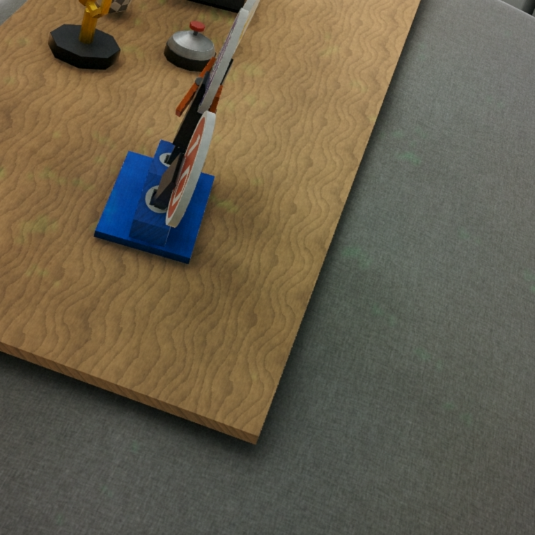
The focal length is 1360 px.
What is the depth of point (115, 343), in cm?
70.0
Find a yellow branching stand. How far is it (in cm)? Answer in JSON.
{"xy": [79, 39], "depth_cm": 93.9}
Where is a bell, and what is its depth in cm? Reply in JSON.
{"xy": [182, 49], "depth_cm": 96.3}
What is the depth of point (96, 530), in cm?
61.8
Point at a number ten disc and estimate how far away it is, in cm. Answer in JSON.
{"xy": [199, 136], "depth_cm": 68.5}
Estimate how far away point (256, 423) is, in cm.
67.8
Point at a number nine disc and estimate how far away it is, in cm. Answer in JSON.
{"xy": [223, 58], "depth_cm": 72.3}
